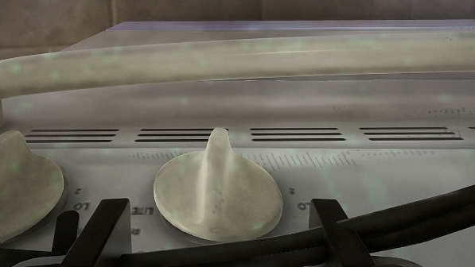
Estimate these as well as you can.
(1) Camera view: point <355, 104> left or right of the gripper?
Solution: right
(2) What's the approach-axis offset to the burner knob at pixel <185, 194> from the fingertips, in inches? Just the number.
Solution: 2.2
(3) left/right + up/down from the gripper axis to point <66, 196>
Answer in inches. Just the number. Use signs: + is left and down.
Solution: +2.5, +0.7
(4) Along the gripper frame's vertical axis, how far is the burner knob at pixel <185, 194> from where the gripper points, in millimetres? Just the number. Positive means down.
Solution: +11
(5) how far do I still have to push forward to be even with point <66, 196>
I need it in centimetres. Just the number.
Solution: 6.9
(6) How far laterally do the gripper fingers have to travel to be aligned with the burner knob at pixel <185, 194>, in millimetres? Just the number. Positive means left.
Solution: +13
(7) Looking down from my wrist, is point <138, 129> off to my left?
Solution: Yes.
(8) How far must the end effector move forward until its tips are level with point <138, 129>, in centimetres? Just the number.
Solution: 14.3
